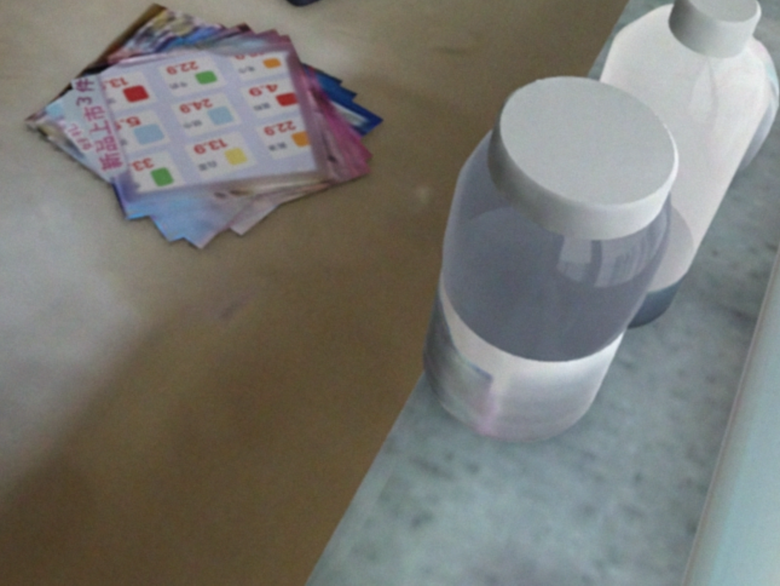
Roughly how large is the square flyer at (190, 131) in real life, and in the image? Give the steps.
Physical size ≈ 14.0 cm
Edge pixels: (98, 150), (321, 106)
Size in the image = √((321 - 98)² + (150 - 106)²) = 227 px
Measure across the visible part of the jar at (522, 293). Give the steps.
Physical size ≈ 6.4 cm
Edge pixels: (441, 265), (625, 330)
Size in the image = √((625 - 441)² + (330 - 265)²) = 195 px
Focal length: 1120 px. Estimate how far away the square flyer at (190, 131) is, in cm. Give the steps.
Distance from the camera = focal length · physical size / size in the image = 1120 · 14.0 / 227 = 69.1 cm
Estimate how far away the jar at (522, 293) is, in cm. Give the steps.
Distance from the camera = focal length · physical size / size in the image = 1120 · 6.4 / 195 = 36.8 cm
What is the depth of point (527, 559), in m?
0.383
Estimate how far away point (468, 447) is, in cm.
40.7
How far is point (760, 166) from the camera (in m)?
0.544
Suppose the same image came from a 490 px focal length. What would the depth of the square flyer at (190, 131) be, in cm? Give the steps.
Distance from the camera = focal length · physical size / size in the image = 490 · 14.0 / 227 = 30.2 cm
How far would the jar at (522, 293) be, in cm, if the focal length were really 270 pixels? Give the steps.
Distance from the camera = focal length · physical size / size in the image = 270 · 6.4 / 195 = 8.9 cm
